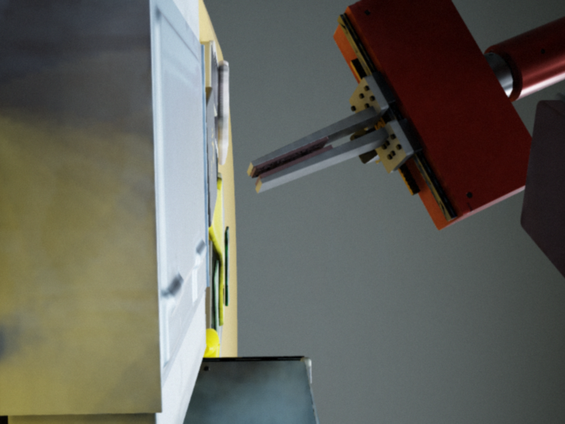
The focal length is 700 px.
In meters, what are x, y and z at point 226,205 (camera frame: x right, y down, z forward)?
(-0.101, -0.011, 1.251)

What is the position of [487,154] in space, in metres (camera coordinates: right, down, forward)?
(0.136, -0.038, 0.463)

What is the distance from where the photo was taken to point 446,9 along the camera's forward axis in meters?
0.49

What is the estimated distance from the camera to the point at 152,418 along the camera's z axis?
0.608ft

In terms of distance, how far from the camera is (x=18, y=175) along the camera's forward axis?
17.6cm

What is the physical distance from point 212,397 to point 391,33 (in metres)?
0.28

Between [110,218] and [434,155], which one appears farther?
[434,155]

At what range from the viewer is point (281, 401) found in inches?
12.29

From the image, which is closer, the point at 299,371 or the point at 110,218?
the point at 110,218

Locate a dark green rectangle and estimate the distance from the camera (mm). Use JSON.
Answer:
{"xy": [226, 253], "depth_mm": 872}

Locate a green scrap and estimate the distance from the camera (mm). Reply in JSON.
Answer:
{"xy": [216, 287], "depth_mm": 815}

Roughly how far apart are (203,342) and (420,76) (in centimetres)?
25.0

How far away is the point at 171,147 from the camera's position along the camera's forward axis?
0.679 ft

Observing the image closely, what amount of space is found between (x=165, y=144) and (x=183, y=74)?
0.05 meters

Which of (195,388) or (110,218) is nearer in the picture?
(110,218)

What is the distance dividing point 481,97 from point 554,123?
401mm

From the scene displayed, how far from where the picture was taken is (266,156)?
1.465ft

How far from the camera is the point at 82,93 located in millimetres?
174

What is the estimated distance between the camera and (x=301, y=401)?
311mm
